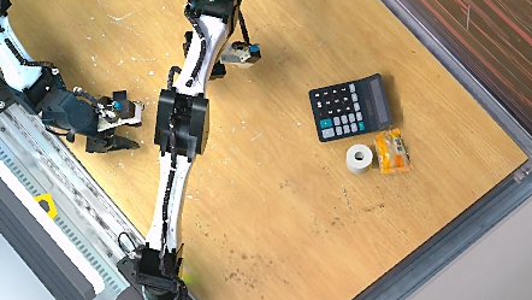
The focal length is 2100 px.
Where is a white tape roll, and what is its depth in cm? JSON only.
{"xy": [366, 151], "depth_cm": 417.6}
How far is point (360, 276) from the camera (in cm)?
409.2
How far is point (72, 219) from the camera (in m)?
4.141
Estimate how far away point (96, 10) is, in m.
4.350
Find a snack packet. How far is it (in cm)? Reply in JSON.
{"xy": [389, 156], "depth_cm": 418.6}
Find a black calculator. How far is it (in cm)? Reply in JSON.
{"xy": [362, 100], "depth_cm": 423.9}
